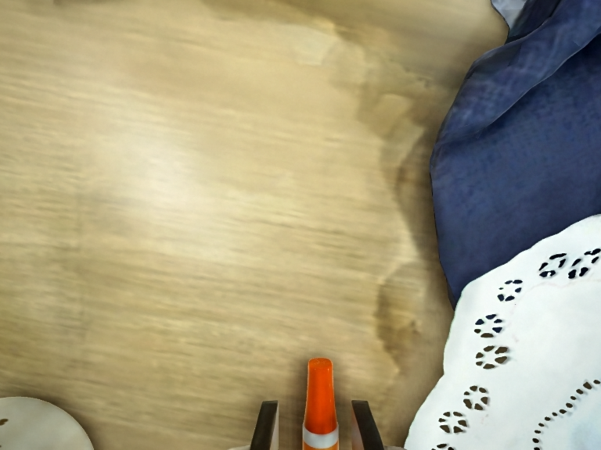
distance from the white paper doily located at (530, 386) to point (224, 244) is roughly 15 cm
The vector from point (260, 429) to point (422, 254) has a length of 10 cm.
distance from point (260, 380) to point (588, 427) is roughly 14 cm
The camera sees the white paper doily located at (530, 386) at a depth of 13 cm.
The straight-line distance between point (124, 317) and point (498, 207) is 18 cm.
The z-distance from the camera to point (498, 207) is 14 cm.
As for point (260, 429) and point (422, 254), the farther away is point (422, 254).
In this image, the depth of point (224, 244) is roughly 15 cm.
